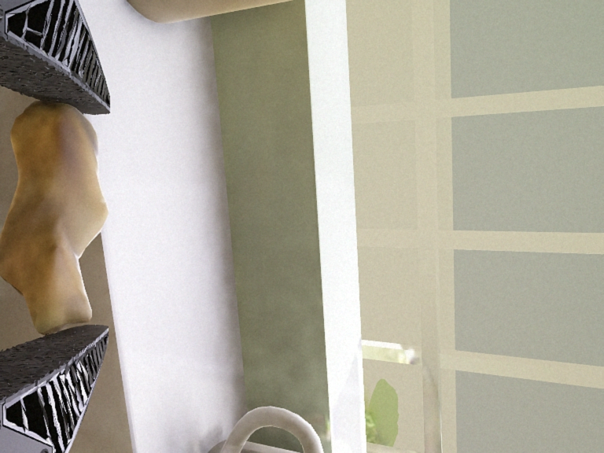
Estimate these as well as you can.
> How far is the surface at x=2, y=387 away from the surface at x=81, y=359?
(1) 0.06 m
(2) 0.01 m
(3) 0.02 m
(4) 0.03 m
4
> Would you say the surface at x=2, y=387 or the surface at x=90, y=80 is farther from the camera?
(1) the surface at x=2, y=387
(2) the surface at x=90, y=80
2
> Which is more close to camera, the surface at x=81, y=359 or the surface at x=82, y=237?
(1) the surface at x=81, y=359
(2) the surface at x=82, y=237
1
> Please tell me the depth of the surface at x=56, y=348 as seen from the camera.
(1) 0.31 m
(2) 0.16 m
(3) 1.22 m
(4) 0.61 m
2
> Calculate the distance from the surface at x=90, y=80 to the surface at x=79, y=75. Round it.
0.01 m.
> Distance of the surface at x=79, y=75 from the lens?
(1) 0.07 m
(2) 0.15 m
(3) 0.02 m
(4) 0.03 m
2
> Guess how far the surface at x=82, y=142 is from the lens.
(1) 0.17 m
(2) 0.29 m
1
